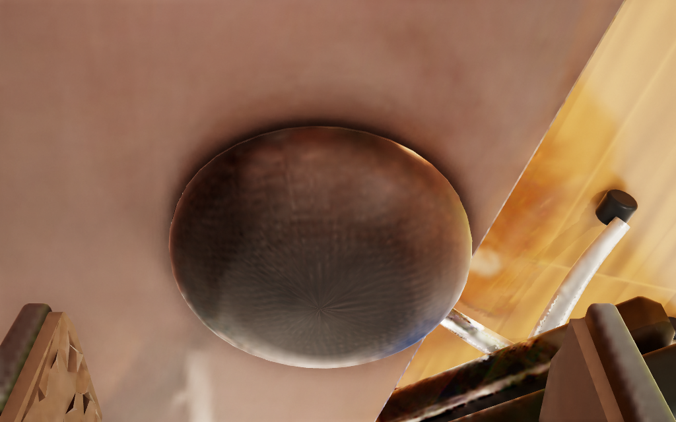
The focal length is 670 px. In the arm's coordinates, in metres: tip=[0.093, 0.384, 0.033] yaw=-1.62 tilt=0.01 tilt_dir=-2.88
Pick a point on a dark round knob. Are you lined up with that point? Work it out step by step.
Dark round knob: pixel (342, 220)
Spot straight below the gripper: (321, 305)
Gap right in the image ≈ 0.003 m
Gap up in the image ≈ 0.016 m
Image right, in the arm's axes = (cos(yaw), sin(yaw)) = (cos(-1.62), sin(-1.62)) = (-0.049, -0.999)
Image up, in the arm's axes = (-sin(yaw), cos(yaw)) = (0.999, -0.049)
Move = gap right · image right + gap up · image up = 0.003 · (-0.049, -0.999) + 0.016 · (0.999, -0.049) = (0.016, -0.004) m
New position = tip + move = (0.093, 0.384) + (0.016, -0.004) = (0.109, 0.380) m
Length of the move = √(0.016² + (-0.004)²) = 0.016 m
Lined up (within 0.02 m)? 0.016 < 0.02, so yes
